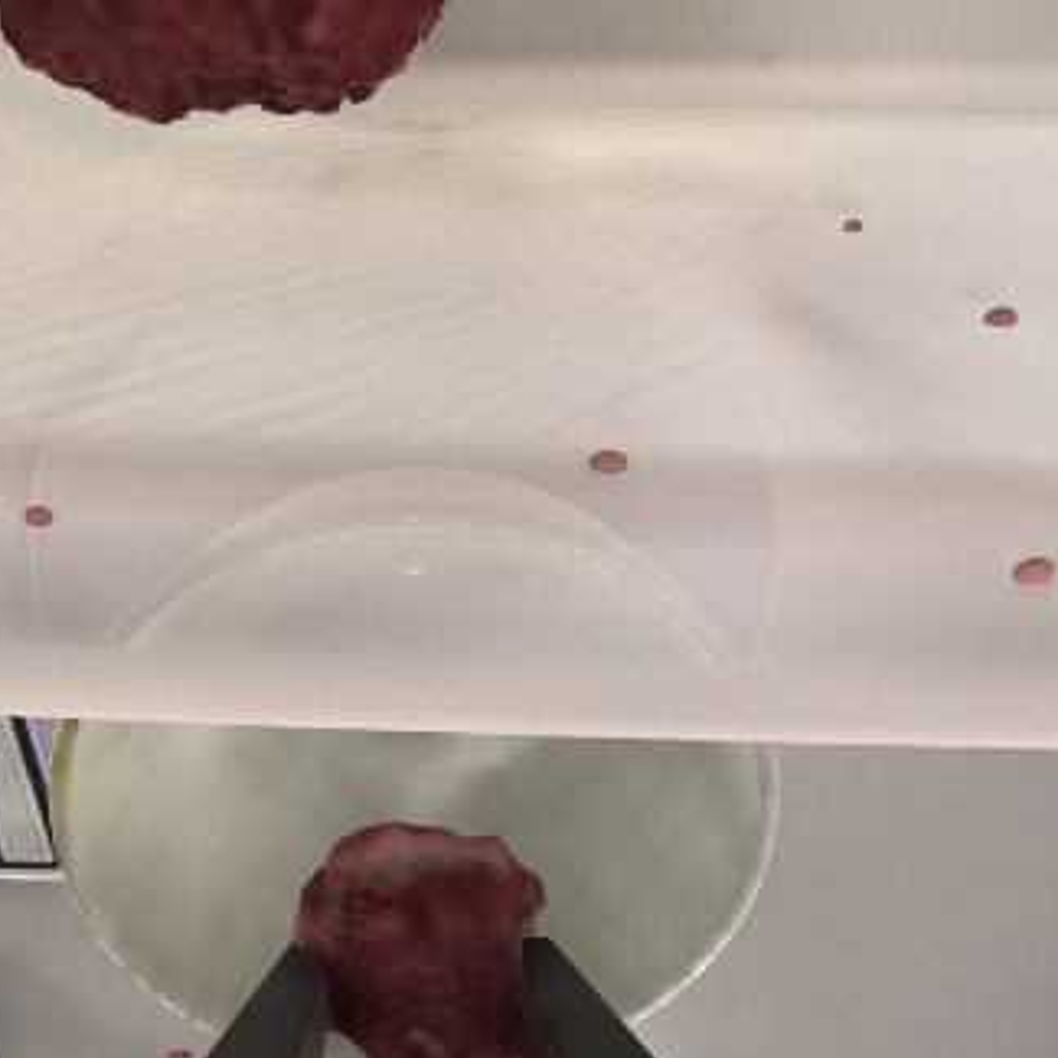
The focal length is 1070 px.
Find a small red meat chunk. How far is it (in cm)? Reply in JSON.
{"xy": [416, 932], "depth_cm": 12.7}
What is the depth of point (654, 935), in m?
0.170
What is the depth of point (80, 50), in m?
0.166
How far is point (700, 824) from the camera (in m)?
0.167
